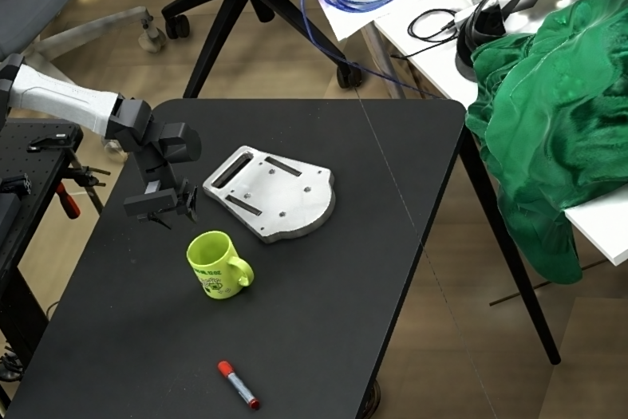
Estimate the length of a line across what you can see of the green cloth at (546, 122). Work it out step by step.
Actual size ≈ 49.2 cm
Endpoints: (546, 15), (546, 280)
Apparent size = 280 - 15 = 265 px
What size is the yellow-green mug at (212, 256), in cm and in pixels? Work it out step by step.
Actual size ≈ 12.5 cm
Endpoints: (199, 236), (236, 292)
Apparent size = √((236 - 199)² + (292 - 236)²) = 67 px
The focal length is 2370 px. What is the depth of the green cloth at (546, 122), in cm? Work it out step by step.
Distance from the camera = focal length × actual size / apparent size = 2370 × 49.2 / 265 = 440.0 cm
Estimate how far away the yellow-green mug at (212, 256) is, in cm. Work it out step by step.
Distance from the camera = focal length × actual size / apparent size = 2370 × 12.5 / 67 = 442.2 cm
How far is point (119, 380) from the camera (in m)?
4.306
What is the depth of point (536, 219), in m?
4.332
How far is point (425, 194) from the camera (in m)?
4.359
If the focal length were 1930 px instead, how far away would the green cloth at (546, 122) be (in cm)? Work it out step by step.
Distance from the camera = focal length × actual size / apparent size = 1930 × 49.2 / 265 = 358.3 cm
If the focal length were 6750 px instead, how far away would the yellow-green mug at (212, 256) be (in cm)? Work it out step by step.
Distance from the camera = focal length × actual size / apparent size = 6750 × 12.5 / 67 = 1259.3 cm
